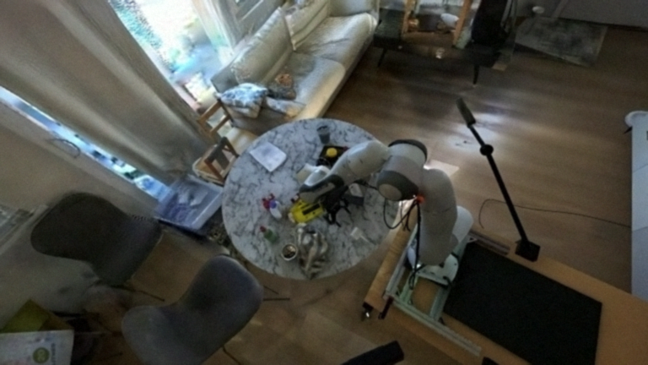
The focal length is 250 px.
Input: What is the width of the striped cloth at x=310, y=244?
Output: 14 cm
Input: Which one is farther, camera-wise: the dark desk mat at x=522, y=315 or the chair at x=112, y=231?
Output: the chair
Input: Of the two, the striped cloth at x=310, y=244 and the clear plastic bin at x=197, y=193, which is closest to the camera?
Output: the striped cloth
